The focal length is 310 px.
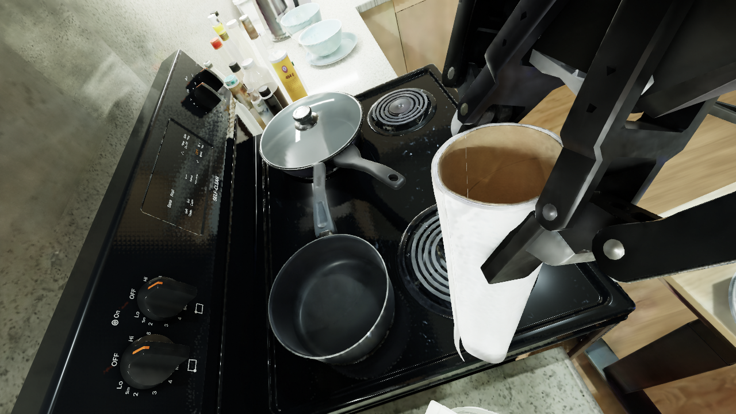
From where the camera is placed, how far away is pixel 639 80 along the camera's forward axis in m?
0.07

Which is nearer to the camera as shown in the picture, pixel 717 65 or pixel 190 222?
pixel 717 65

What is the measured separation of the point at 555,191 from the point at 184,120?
67.5 cm

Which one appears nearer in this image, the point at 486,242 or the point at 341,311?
the point at 486,242

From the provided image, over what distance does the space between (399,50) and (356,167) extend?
4.283 feet

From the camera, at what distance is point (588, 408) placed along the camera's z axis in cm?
41.5

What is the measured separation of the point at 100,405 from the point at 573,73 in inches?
17.01

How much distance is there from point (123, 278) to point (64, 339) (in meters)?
0.08

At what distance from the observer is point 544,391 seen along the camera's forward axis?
0.44 metres

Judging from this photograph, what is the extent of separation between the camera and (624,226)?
73mm

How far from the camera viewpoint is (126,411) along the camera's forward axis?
0.30 m

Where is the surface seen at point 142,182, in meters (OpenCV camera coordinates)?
(-0.329, -0.036, 0.447)

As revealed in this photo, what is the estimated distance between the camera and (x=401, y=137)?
758 millimetres

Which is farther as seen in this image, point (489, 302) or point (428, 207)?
point (428, 207)

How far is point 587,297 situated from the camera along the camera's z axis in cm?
44.6

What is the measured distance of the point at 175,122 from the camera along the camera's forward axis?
575 mm

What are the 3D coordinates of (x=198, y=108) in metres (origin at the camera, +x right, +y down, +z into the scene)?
(-0.363, -0.212, 0.656)
